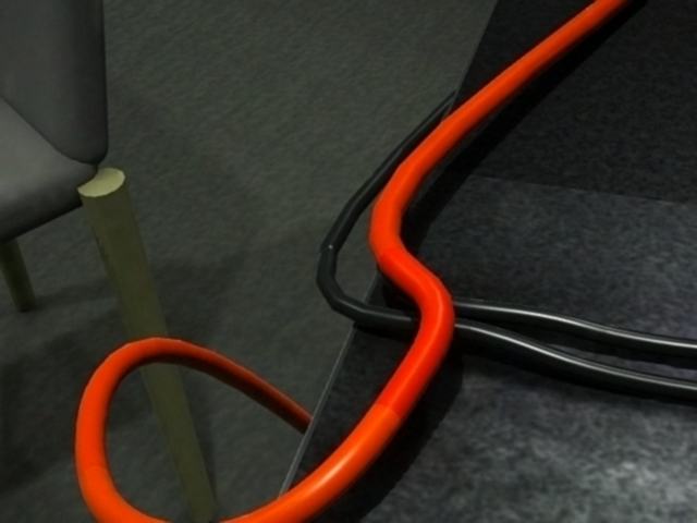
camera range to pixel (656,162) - 35 centimetres
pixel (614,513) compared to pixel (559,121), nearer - pixel (614,513)
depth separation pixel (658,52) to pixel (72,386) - 103 centimetres
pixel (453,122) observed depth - 33 centimetres
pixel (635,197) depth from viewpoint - 33 centimetres
